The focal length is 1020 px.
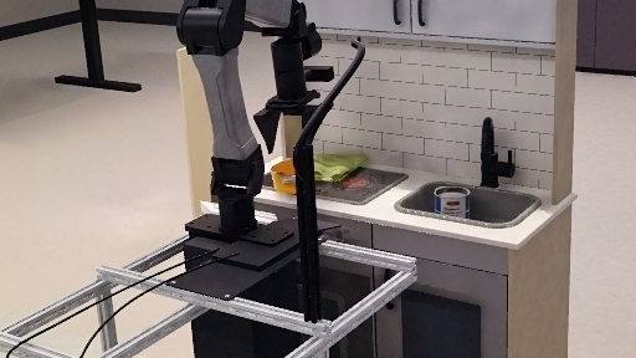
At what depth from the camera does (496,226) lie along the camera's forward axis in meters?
1.770

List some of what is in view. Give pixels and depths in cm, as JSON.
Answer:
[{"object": "tap spout", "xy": [487, 136], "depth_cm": 185.8}, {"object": "green cloth", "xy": [331, 164], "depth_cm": 211.9}]

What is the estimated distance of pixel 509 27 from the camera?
1837mm

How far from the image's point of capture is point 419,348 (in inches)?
74.22

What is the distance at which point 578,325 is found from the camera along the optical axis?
112.99 inches

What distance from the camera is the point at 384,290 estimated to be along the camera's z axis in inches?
63.68

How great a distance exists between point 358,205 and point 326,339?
0.481 m

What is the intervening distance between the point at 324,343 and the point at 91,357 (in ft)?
4.982

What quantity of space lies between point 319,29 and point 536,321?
0.719 m

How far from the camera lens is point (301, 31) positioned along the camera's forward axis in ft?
6.082

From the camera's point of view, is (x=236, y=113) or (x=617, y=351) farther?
(x=617, y=351)

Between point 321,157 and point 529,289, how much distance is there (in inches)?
22.21

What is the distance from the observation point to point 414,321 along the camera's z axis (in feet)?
6.144

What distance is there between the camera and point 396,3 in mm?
1935

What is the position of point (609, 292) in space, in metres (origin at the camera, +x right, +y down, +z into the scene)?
(0.873, 0.341, 3.055)

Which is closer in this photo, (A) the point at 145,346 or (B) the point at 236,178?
(A) the point at 145,346

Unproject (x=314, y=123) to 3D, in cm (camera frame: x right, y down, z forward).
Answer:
(-0.4, -7.7, 141.5)

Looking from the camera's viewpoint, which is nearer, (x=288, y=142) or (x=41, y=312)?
(x=41, y=312)
